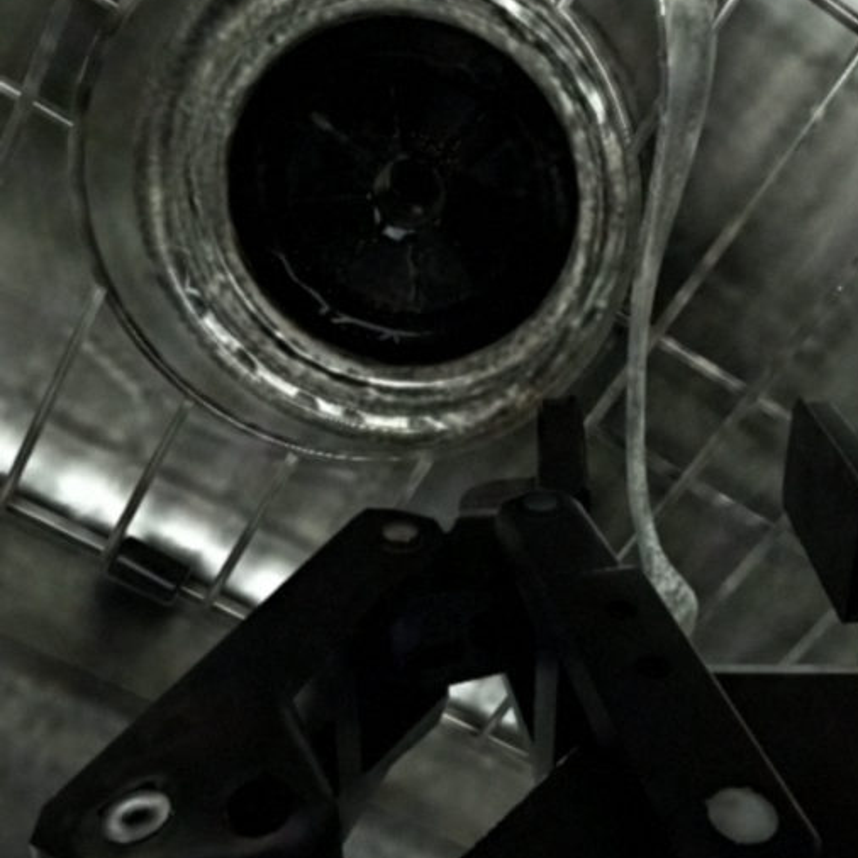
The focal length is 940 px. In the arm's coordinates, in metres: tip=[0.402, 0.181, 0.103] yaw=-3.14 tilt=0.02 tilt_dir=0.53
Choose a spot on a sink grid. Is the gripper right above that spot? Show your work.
Sink grid: at (126, 560)
Spot straight below the gripper: (641, 326)
Error right in the image ~ -0.126 m
Error up in the image ~ -0.054 m
Image right, in the arm's axes = (cos(yaw), sin(yaw)) = (cos(-3.14), sin(-3.14)) = (-1.000, -0.002)
Image up, in the arm's axes = (-sin(yaw), cos(yaw)) = (0.002, -1.000)
Move = error right * image right + error up * image up = -0.126 * (-1.000, -0.002) + (-0.054) * (0.002, -1.000) = (0.126, 0.054) m
Target = tip + move = (0.402, 0.181) + (0.126, 0.054) = (0.528, 0.235) m
Length of the move = sqrt(0.126**2 + 0.054**2) = 0.137 m
Lined up (within 0.02 m)? 0.137 >= 0.02, so no
